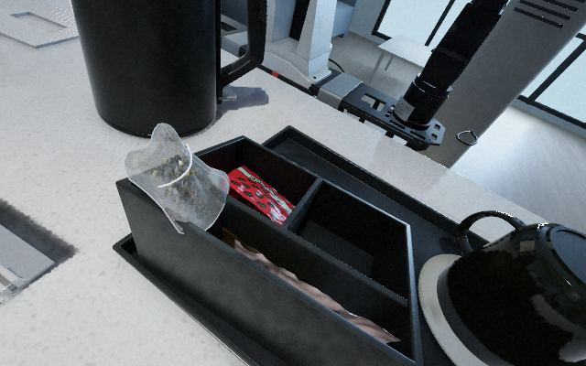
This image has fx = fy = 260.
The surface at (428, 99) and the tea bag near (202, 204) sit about fifty-four centimetres from each other.
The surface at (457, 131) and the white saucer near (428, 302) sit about one hundred fifty-four centimetres from each other.
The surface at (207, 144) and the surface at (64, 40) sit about twenty-nine centimetres from each other.
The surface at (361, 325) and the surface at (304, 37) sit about fifty-eight centimetres from each other.
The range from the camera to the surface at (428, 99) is fifty-three centimetres.
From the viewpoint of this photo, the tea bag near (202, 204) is thirteen centimetres away.
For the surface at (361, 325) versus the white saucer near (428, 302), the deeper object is the white saucer near (428, 302).
